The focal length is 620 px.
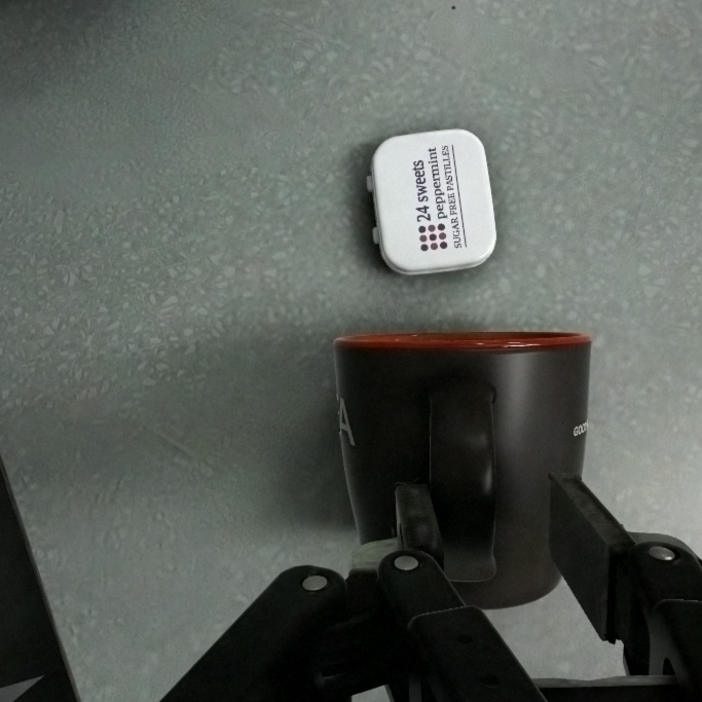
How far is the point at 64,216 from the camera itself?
0.923ft

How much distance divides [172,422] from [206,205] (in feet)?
0.323

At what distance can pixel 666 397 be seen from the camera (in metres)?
0.268

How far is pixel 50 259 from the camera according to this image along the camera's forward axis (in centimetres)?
27.9

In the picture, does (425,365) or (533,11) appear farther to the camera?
(533,11)

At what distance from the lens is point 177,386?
10.73 inches

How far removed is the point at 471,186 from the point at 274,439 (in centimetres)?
13.6

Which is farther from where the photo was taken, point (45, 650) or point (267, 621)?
point (45, 650)

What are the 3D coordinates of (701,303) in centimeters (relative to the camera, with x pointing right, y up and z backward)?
(15.1, 2.0, -27.2)

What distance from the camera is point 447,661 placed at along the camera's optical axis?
0.086m

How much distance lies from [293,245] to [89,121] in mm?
111

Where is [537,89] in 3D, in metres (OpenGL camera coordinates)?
(0.084, 0.118, -0.283)

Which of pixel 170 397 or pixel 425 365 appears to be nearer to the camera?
pixel 425 365

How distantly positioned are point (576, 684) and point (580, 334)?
145mm

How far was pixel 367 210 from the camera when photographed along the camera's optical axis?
0.915 feet

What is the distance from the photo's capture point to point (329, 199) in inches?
11.01

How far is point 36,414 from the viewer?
27.2 cm
